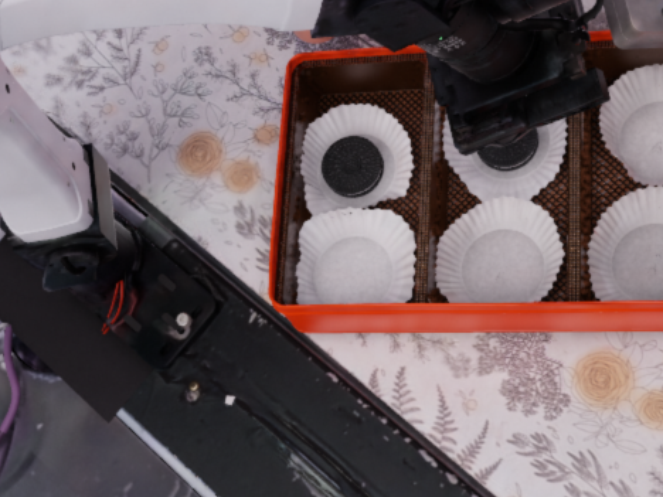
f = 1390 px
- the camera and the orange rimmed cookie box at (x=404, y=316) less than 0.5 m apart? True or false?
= False.
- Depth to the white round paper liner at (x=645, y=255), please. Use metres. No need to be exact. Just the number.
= 0.98
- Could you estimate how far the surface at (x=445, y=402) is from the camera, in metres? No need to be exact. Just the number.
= 0.99
